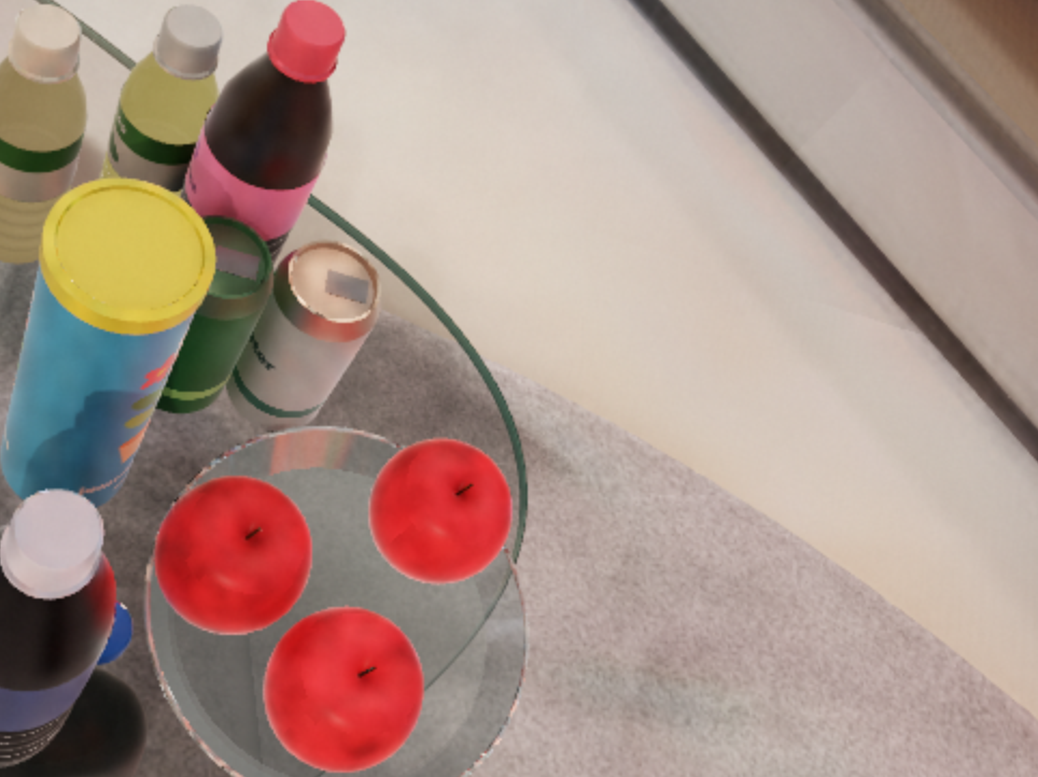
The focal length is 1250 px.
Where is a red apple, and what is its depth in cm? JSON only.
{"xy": [255, 547], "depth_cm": 58.7}
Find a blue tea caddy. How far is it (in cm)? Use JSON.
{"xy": [132, 313], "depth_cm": 47.8}
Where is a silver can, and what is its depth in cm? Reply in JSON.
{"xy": [291, 338], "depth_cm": 62.2}
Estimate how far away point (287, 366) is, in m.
0.641
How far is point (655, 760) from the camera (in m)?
1.122
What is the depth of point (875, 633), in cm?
128.4
